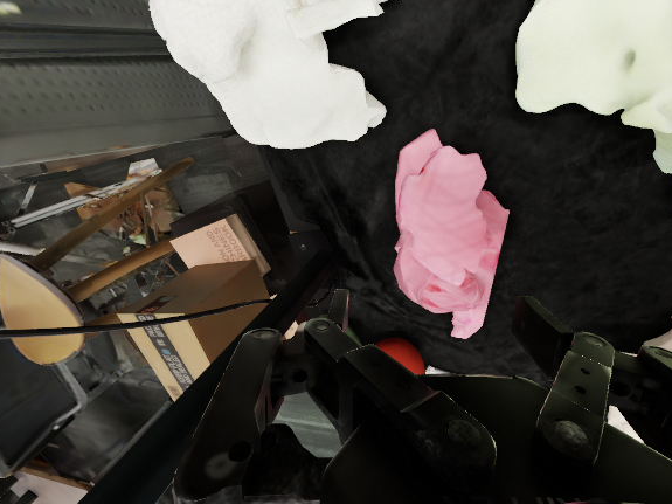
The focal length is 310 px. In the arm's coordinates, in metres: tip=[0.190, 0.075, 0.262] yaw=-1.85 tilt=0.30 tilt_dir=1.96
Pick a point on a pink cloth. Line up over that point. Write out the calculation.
Pink cloth: at (471, 219)
Spot straight below the gripper: (443, 206)
Gap right in the image ≈ 0.029 m
Gap up in the image ≈ -0.010 m
Image right, in the arm's axes = (cos(yaw), sin(yaw)) = (cos(-1.85), sin(-1.85)) = (-0.276, -0.961)
Image up, in the arm's axes = (-sin(yaw), cos(yaw)) = (0.961, -0.276)
Move = gap right × image right + gap up × image up = 0.029 × (-0.276, -0.961) + (-0.010) × (0.961, -0.276) = (-0.018, -0.025) m
New position = tip + move = (0.190, 0.075) + (-0.018, -0.025) = (0.172, 0.050) m
Distance to move = √((-0.018)² + (-0.025)²) = 0.031 m
Lined up before moving (within 0.02 m)? 0.031 ≥ 0.02, so no
